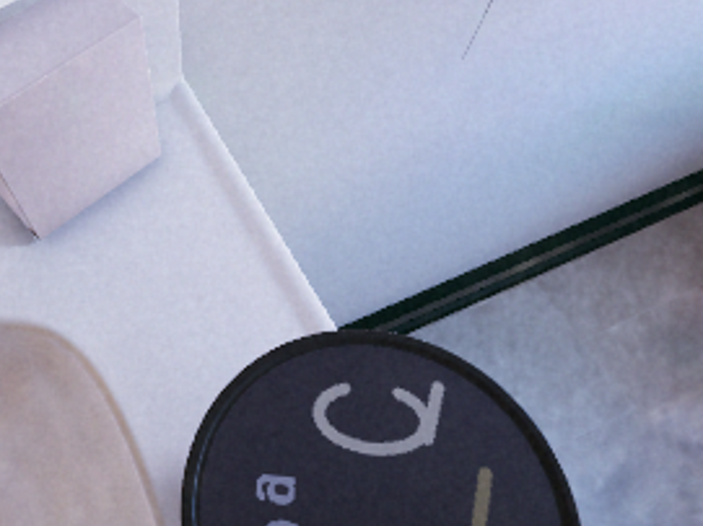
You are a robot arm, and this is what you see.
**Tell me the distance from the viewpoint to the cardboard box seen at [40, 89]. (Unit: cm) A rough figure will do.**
About 18 cm

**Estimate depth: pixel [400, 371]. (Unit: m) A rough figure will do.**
About 0.12 m

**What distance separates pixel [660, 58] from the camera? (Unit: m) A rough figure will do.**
About 0.76 m

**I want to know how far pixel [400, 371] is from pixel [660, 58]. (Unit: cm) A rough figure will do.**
About 75 cm

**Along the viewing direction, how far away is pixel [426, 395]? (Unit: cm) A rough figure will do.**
About 12 cm

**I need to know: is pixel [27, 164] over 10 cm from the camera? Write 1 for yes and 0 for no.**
1

